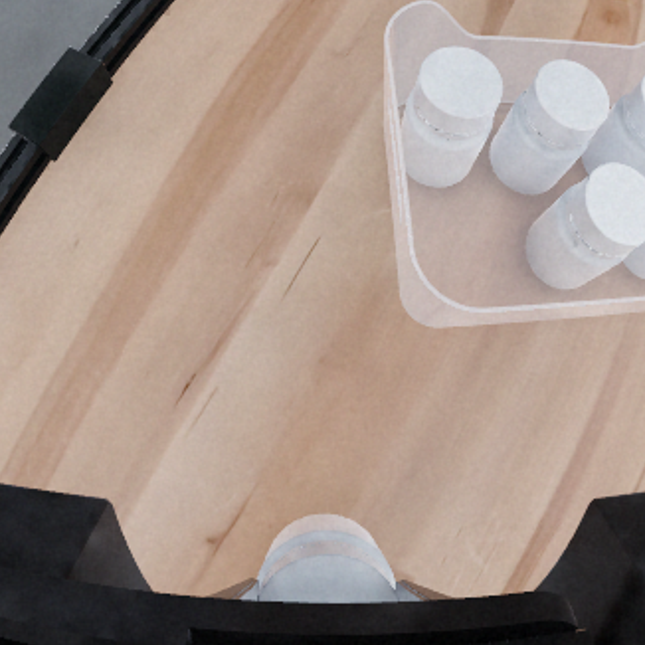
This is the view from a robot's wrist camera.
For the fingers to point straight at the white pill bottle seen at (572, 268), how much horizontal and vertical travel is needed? Right by 0.116 meters / up by 0.048 meters
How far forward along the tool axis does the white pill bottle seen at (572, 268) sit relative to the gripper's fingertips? 0.137 meters
